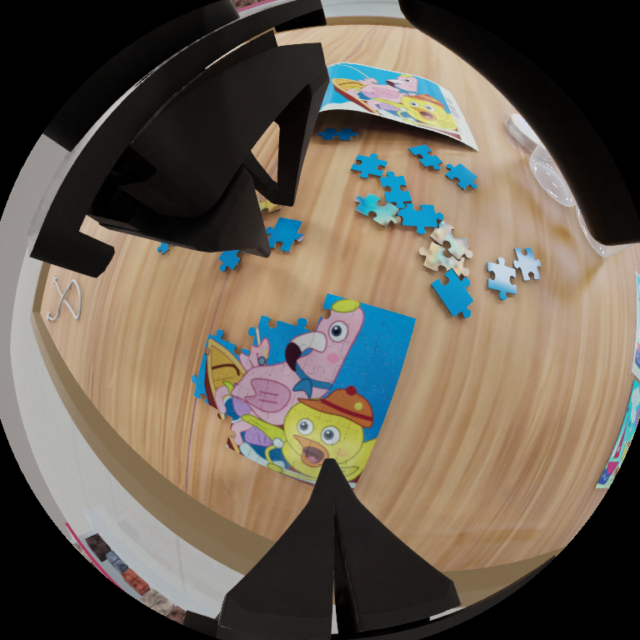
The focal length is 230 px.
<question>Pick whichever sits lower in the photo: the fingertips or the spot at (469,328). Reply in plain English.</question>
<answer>The fingertips are lower in the photo.</answer>
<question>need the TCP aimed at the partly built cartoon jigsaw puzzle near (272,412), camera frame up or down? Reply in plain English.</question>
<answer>As shown by the wrist cam, the gripper reaches the partly built cartoon jigsaw puzzle near (272,412) in aim by moving up.</answer>
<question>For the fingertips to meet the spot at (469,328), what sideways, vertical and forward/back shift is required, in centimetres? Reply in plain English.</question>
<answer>The move that takes the tool tip to the spot at (469,328), in its own frame, is 7.2 centimeters to the right, 5.7 centimeters up and 2.5 centimeters forward.</answer>
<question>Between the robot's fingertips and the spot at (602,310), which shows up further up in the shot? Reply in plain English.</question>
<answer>In the shot, the spot at (602,310) appears further up.</answer>
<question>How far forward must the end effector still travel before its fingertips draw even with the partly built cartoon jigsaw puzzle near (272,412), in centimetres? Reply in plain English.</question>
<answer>Along the gripper's pointing direction, the partly built cartoon jigsaw puzzle near (272,412) lies ahead of the fingertips by 2.5 centimeters.</answer>
